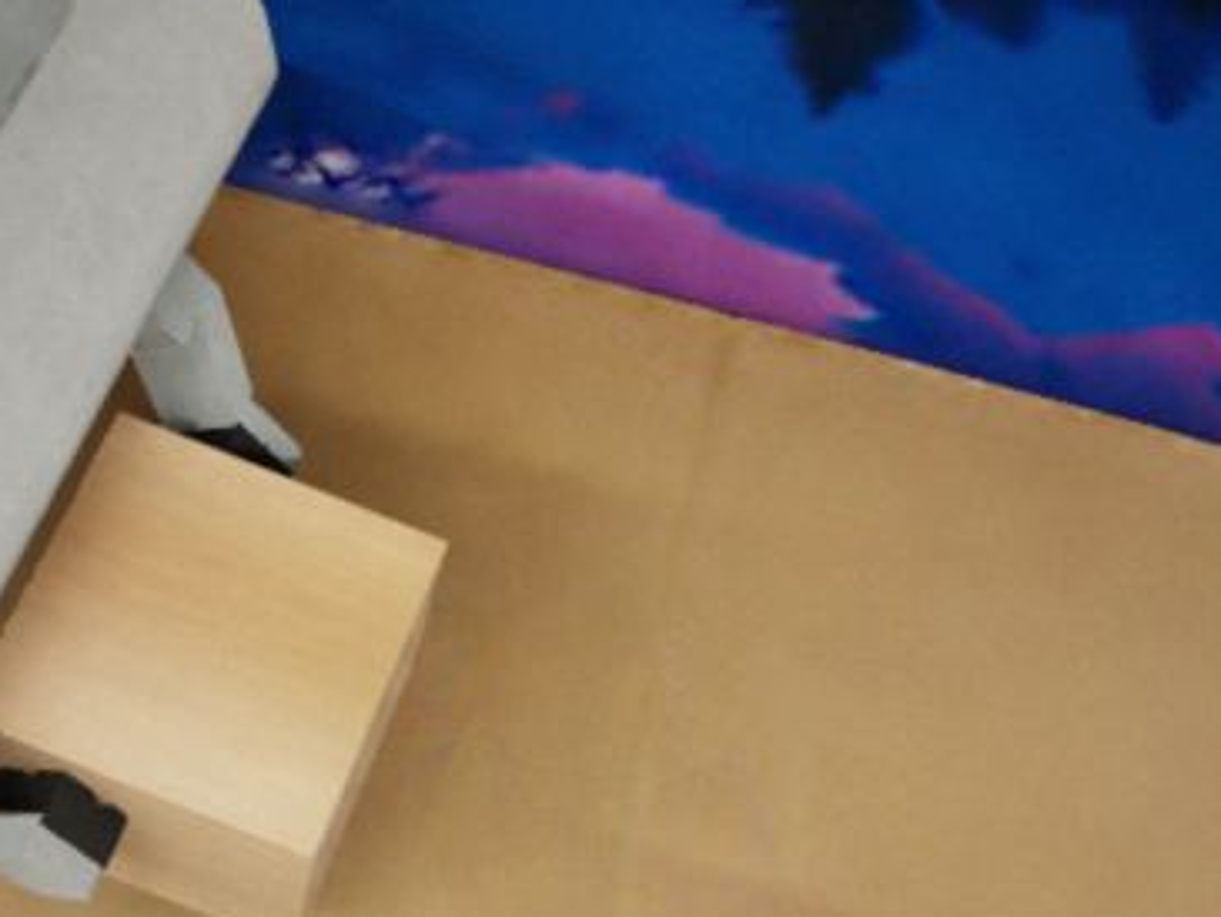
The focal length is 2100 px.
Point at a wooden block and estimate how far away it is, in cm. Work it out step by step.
Pixel: (209, 727)
Edges: (20, 599), (375, 749)
Size in pixels = sqrt((375 - 20)^2 + (749 - 599)^2) = 385 px
Real size: about 6.2 cm
Distance from the camera = focal length * real size / size in pixels = 2100 * 6.2 / 385 = 33.8 cm
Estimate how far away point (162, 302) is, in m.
0.347
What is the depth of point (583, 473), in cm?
45.0
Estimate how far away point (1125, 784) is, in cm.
43.5
